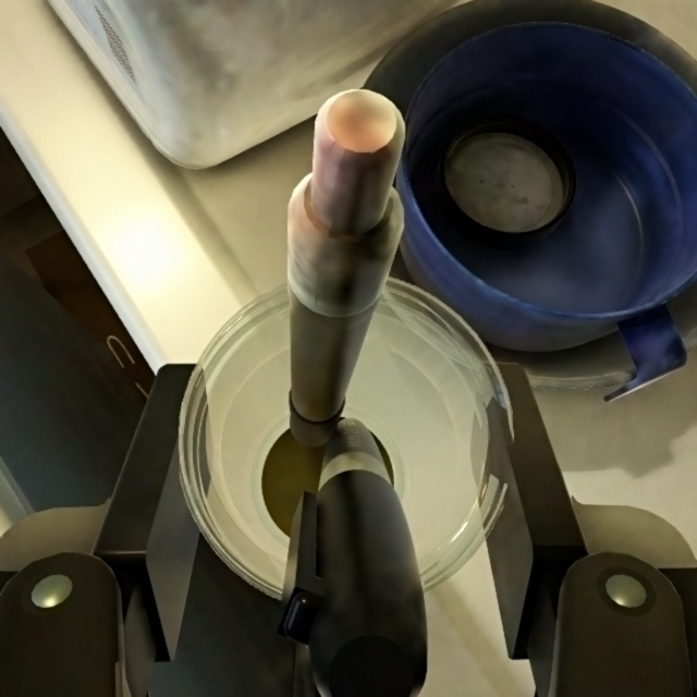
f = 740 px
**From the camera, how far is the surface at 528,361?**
264mm

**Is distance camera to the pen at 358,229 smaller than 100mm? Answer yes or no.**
yes

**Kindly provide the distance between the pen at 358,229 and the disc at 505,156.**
235mm

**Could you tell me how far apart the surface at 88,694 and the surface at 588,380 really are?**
193mm

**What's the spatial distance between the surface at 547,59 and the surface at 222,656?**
492mm

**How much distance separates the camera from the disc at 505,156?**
279mm

